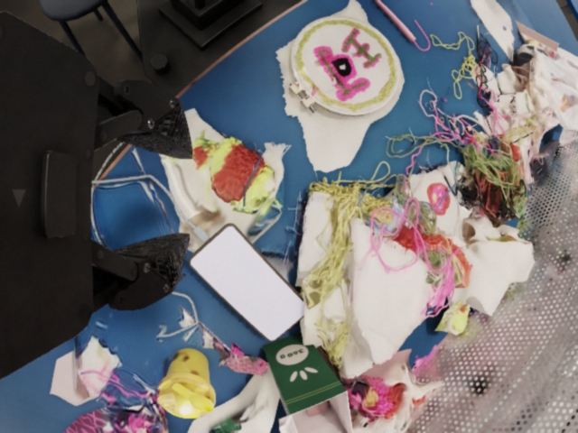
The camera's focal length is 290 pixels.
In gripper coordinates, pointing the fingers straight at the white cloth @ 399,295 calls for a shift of 0.199 meters to the right and 0.119 meters down.
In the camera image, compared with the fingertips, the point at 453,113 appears higher.
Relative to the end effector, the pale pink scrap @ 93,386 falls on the left.
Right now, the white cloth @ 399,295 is 0.270 meters from the gripper tips.
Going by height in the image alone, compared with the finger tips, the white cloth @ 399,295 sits lower.
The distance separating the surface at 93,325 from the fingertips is 0.303 meters.
